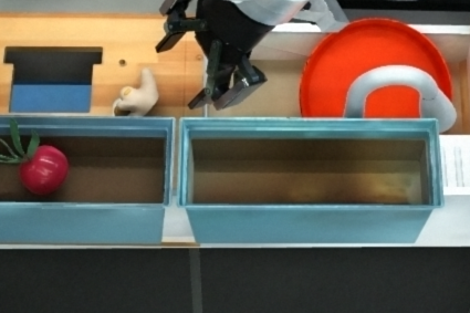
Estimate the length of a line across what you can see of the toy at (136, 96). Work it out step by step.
Real span ≈ 3.7 cm
Edges: (126, 86), (149, 109)
Span in pixels = √((149 − 126)² + (109 − 86)²) = 33 px
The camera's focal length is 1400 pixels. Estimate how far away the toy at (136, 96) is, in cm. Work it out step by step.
Distance = focal length × real span / span in pixels = 1400 × 3.7 / 33 = 157.0 cm
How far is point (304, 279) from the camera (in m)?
1.629
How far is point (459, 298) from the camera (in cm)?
169.3
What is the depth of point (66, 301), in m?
1.663
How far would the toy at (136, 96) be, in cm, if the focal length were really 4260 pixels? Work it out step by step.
Distance = focal length × real span / span in pixels = 4260 × 3.7 / 33 = 477.6 cm
